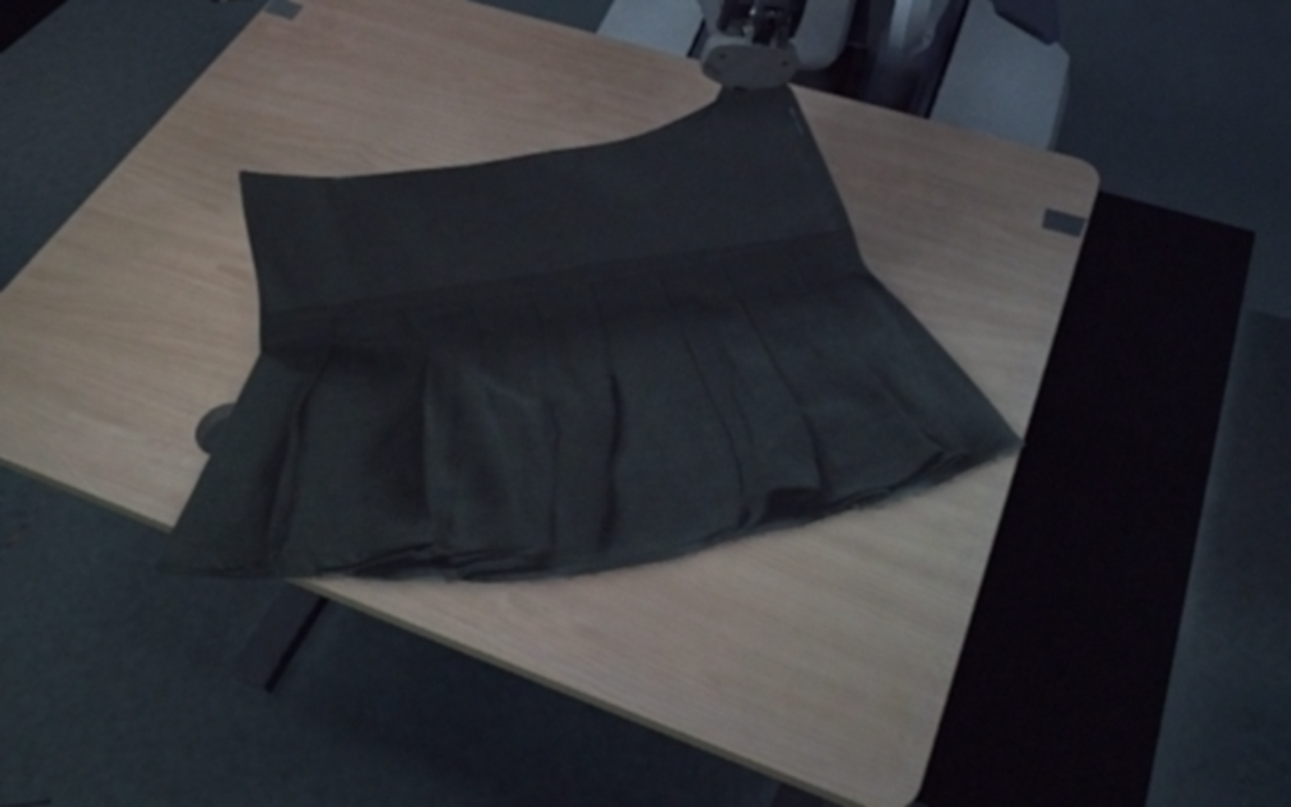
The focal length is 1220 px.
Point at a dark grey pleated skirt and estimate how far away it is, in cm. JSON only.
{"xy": [414, 380], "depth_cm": 92.5}
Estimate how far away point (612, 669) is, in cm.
79.5
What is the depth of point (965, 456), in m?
0.874
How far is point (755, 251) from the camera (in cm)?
86.8
